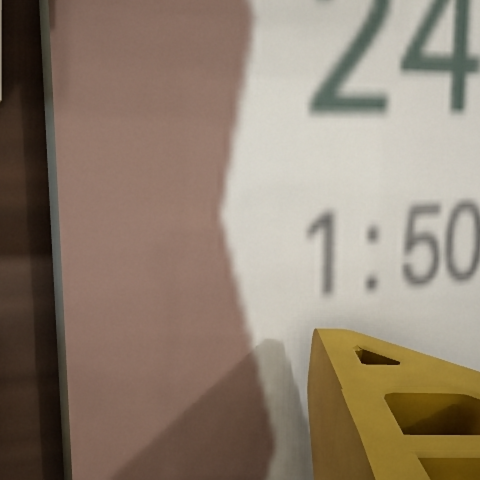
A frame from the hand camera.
Query: With 1 centimetre more along my pointing direction, would I still be short of the spot at pixel (301, 7)?
Result: Yep
Query: In the left-right direction, how far is the spot at pixel (301, 7) from the fingers? Say it as you would aloud.
Result: Two centimetres right
